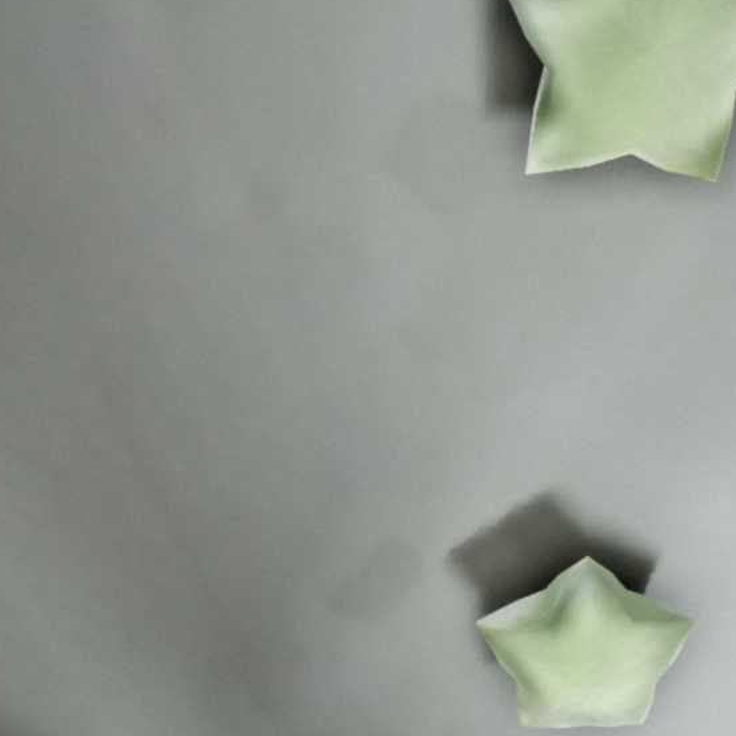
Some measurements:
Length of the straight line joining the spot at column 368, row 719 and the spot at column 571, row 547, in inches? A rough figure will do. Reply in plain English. Straight line: 1 in.
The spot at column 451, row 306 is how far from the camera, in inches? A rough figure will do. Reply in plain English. That's 3 in.
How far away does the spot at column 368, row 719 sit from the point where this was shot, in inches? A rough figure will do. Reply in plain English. It's 3 in away.
